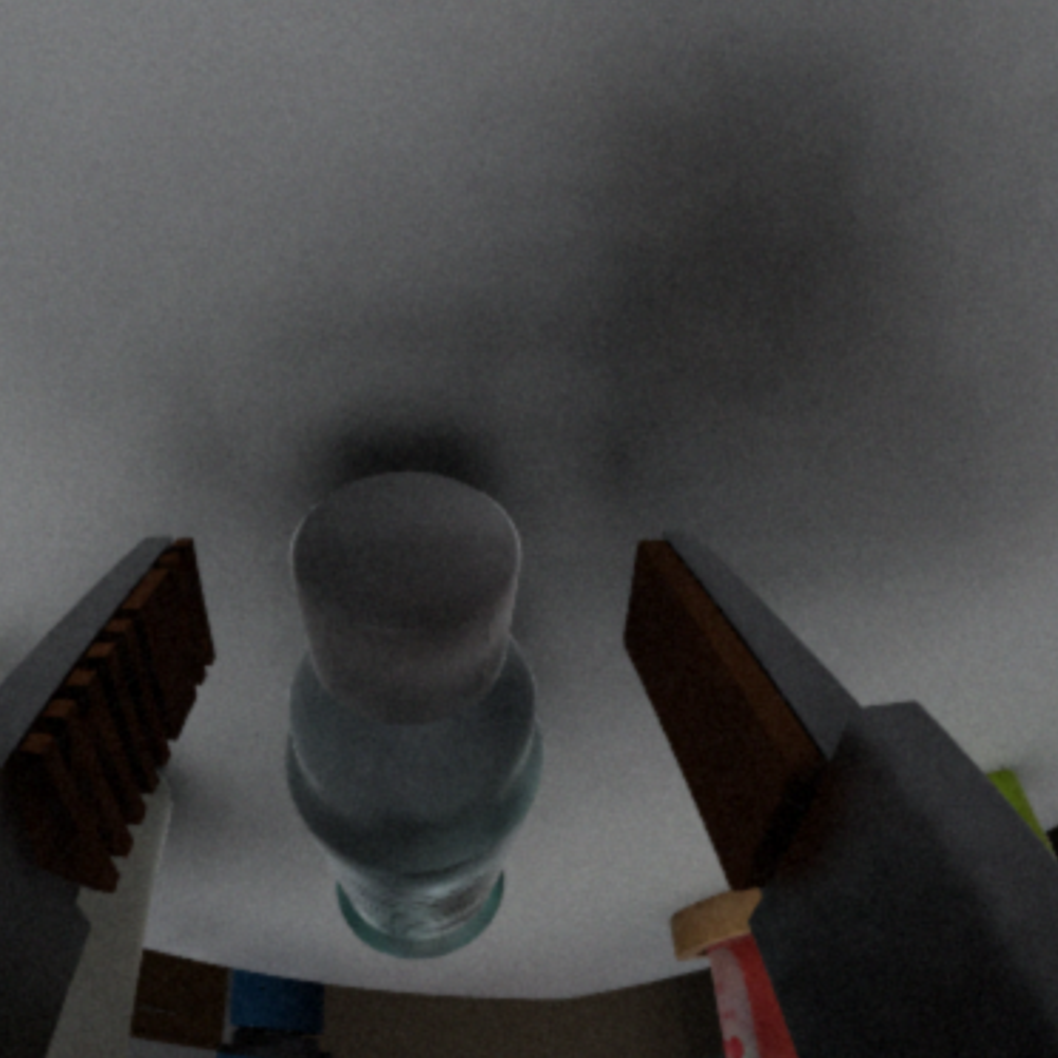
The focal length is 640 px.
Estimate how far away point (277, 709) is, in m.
0.135
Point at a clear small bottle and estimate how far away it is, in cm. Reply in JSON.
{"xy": [413, 797], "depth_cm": 8.1}
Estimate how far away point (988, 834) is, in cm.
2.4
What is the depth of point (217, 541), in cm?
9.8
